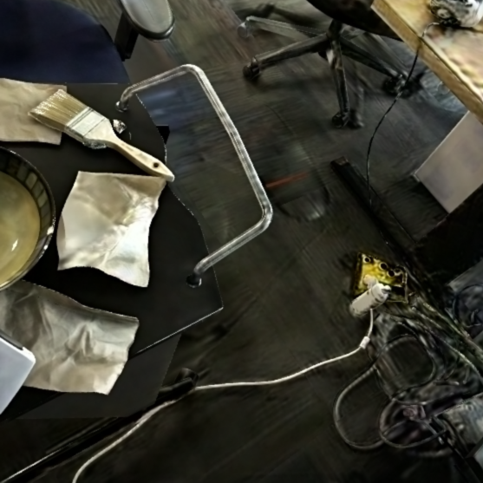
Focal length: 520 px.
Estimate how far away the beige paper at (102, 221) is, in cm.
61.3
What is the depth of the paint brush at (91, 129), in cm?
70.1
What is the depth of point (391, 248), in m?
1.70
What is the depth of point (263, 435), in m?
1.26
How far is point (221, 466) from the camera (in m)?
1.19
